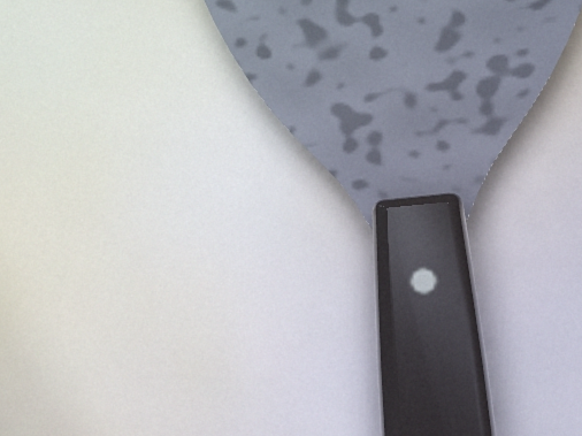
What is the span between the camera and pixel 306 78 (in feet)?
0.653

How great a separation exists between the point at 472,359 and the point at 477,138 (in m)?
0.056

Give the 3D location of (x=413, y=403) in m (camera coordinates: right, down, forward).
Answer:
(0.028, 0.042, 0.164)

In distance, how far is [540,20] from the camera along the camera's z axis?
0.190 metres

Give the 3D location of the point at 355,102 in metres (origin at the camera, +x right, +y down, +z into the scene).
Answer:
(0.017, -0.030, 0.194)

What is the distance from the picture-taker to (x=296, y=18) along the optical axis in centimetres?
20.4

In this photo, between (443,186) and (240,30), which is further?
(240,30)

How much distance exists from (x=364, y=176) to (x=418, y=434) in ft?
0.213

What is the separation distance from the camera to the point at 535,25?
190 millimetres

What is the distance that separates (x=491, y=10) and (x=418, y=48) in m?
0.022

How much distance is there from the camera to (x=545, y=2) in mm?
191

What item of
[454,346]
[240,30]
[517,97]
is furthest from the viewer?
[240,30]

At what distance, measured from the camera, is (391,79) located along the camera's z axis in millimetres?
194

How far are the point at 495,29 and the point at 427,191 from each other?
0.047 meters

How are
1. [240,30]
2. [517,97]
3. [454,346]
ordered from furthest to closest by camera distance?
[240,30] > [517,97] > [454,346]

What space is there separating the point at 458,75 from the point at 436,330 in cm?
6.7

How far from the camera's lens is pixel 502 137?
0.184 metres

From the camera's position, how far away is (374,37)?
0.198 meters

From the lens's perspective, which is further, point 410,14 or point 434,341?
point 410,14

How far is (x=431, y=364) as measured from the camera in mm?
165

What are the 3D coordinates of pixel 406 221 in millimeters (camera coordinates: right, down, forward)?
(28, 1, 176)

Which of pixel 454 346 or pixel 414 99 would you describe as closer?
pixel 454 346
